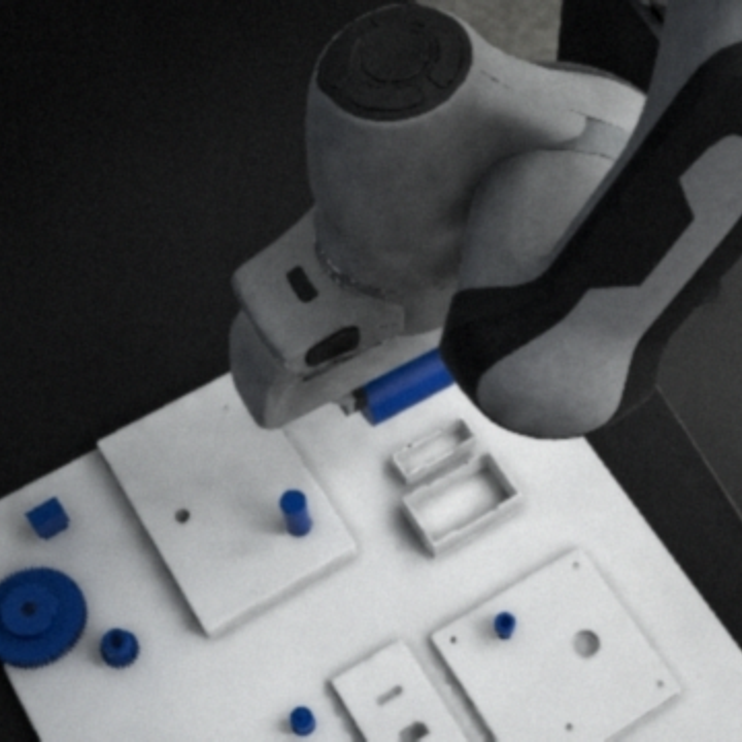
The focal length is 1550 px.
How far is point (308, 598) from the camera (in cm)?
95.7
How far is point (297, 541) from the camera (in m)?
0.96
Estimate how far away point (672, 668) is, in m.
0.94
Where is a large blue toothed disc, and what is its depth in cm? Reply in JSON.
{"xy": [52, 615], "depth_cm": 92.5}
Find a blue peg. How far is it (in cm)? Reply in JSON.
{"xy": [301, 526], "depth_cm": 95.1}
